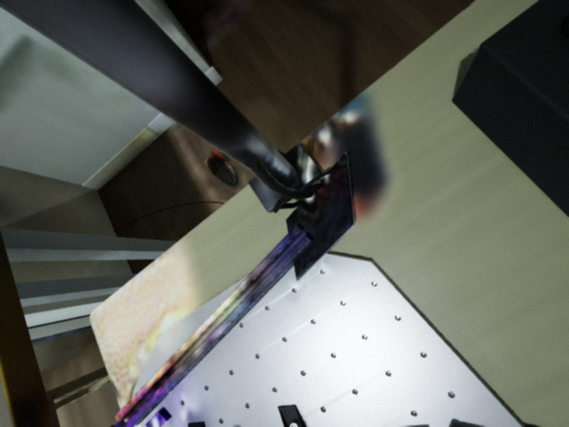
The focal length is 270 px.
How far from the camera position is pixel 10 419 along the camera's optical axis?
353 mm

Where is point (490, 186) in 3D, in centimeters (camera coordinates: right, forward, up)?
(21.4, 28.2, 2.8)

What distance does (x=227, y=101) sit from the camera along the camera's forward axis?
17.7cm

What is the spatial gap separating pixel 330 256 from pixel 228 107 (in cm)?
19.9

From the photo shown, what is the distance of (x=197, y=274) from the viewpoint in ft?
1.225

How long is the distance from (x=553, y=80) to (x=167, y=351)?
0.479 m

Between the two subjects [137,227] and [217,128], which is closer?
[217,128]

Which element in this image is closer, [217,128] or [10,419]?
[217,128]

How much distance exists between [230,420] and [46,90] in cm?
137.0

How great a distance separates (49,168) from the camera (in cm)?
136.0

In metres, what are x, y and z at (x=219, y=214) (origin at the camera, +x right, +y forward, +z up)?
(-0.090, 0.376, -0.002)

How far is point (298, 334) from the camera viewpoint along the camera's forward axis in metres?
0.310

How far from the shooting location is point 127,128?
1.417 m

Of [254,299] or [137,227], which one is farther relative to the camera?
[137,227]

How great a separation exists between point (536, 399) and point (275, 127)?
1.266 meters

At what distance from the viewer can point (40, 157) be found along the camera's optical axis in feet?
4.225

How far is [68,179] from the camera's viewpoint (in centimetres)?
147.7
